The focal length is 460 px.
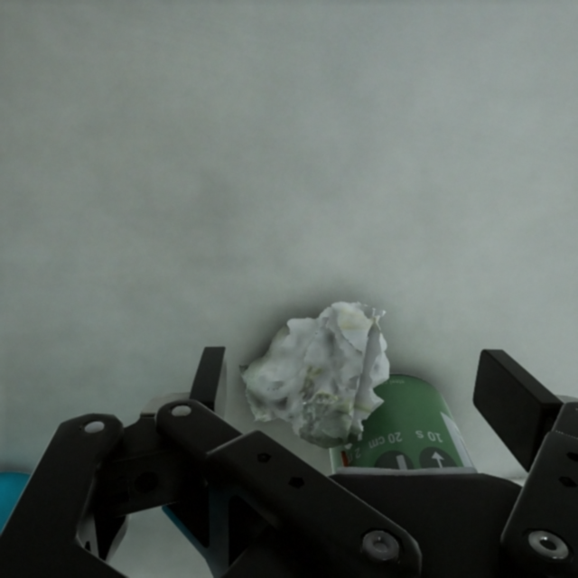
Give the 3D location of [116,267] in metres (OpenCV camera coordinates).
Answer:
(-0.076, -0.009, 0.205)

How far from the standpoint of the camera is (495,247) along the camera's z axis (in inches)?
8.13

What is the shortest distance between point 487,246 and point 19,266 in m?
0.207

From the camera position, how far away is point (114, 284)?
209mm

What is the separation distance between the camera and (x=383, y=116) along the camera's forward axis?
17.7 cm

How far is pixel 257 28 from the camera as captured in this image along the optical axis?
162 mm

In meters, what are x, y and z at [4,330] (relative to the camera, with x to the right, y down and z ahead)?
(-0.135, 0.020, 0.219)

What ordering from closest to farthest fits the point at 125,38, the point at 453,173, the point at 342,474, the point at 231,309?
the point at 342,474
the point at 125,38
the point at 453,173
the point at 231,309

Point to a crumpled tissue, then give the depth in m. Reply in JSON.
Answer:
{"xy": [334, 382], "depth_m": 0.194}

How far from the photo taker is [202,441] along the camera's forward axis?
3.80 inches

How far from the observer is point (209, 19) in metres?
0.160

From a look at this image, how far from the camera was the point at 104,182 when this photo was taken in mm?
186

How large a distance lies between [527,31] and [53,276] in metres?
0.213

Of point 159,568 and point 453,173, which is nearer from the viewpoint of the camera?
point 453,173

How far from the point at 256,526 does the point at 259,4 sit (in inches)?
6.27

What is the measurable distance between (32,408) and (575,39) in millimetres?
294

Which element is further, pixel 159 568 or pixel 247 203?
pixel 159 568

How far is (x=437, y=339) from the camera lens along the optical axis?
9.07 inches
